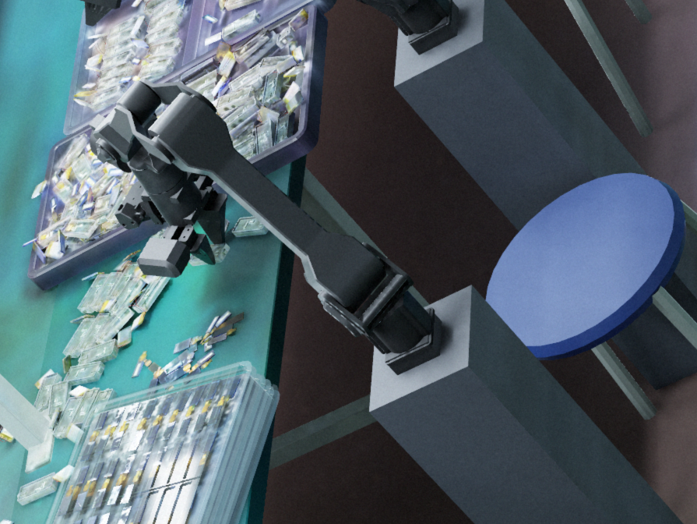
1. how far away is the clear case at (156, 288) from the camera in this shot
420 centimeters
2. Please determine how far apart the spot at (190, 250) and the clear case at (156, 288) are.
19 centimeters
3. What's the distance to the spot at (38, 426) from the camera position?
413 centimeters
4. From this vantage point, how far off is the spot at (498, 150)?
427 centimeters
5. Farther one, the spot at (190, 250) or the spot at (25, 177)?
the spot at (25, 177)
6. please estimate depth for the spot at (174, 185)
398 centimeters
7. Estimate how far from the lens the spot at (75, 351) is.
423 centimeters
